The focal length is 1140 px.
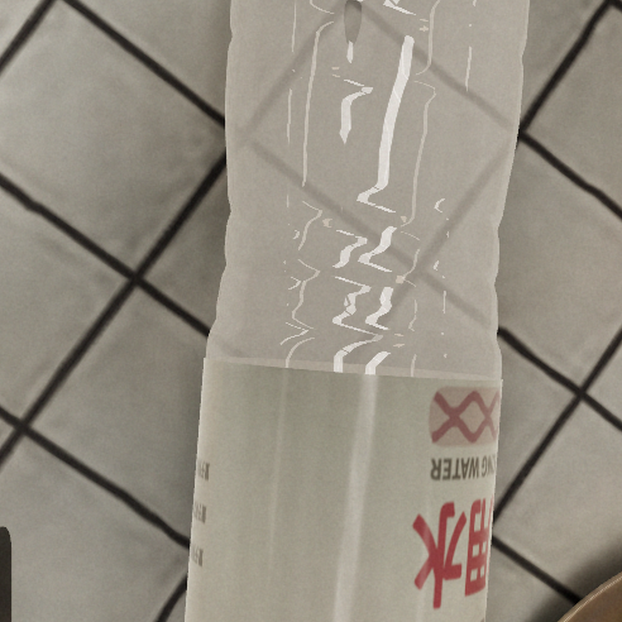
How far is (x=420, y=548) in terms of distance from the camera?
0.618 feet

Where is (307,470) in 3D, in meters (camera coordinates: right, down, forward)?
(0.000, 0.026, 0.187)

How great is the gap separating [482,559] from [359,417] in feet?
0.12

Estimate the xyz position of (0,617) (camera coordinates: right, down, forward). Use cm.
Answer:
(-3.9, 3.8, 14.3)

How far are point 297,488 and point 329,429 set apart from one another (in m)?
0.01

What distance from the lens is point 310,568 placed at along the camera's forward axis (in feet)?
0.61

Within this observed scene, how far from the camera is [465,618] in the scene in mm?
196

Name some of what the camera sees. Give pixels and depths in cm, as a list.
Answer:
- clear water bottle [376, 24]: 18.7 cm

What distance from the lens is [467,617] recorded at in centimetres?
19.6

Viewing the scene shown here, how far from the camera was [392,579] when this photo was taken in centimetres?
18.7

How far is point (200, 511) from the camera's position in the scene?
20.3 cm

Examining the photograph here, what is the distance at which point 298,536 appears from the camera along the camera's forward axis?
0.613 feet

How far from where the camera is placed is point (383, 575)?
186 millimetres
